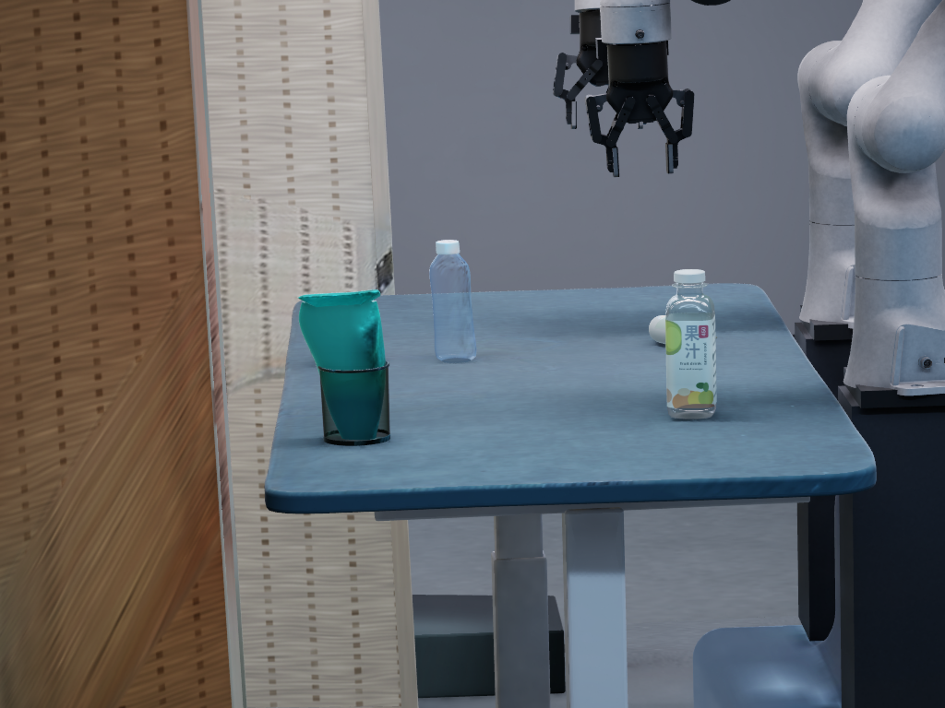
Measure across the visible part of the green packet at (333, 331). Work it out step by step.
Physical size ≈ 9.7 cm
Endpoints: (302, 334), (381, 328)
Size in the image = √((381 - 302)² + (334 - 328)²) = 79 px
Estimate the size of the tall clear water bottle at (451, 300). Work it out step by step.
Physical size ≈ 14.9 cm
Endpoints: (448, 254), (456, 363)
Size in the image = √((456 - 448)² + (363 - 254)²) = 109 px
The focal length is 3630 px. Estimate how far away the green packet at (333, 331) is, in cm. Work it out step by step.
Depth = focal length · physical size / size in the image = 3630 · 9.7 / 79 = 445.7 cm
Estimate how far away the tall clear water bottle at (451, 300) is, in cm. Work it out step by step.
Depth = focal length · physical size / size in the image = 3630 · 14.9 / 109 = 496.2 cm
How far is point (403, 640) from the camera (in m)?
5.751
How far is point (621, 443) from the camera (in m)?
4.380
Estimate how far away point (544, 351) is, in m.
5.023
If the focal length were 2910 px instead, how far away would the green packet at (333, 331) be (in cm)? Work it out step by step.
Depth = focal length · physical size / size in the image = 2910 · 9.7 / 79 = 357.3 cm
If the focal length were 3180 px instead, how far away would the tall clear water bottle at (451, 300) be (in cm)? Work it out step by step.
Depth = focal length · physical size / size in the image = 3180 · 14.9 / 109 = 434.7 cm
